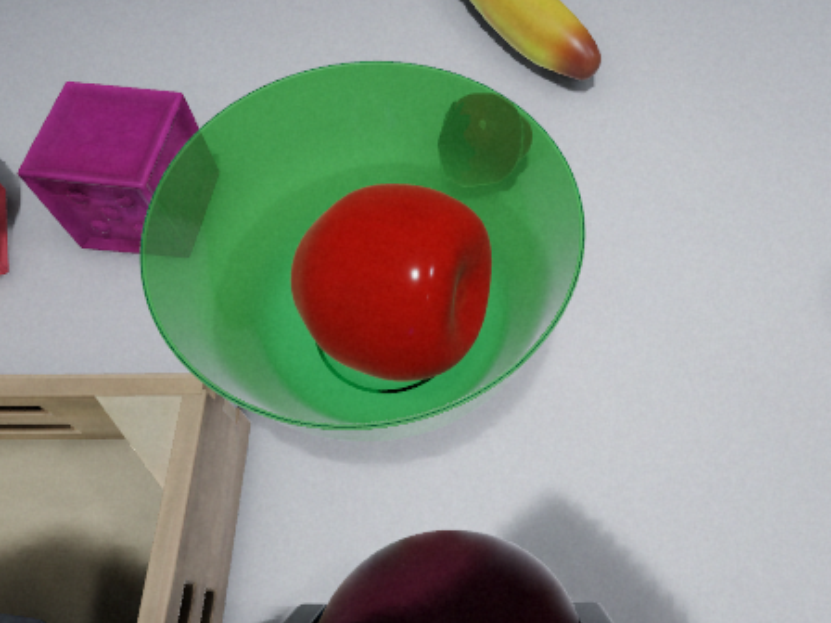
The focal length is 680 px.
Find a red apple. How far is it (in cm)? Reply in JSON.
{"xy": [396, 319], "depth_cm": 23.8}
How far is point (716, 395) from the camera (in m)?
0.295
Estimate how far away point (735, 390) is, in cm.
29.6
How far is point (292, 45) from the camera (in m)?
0.392
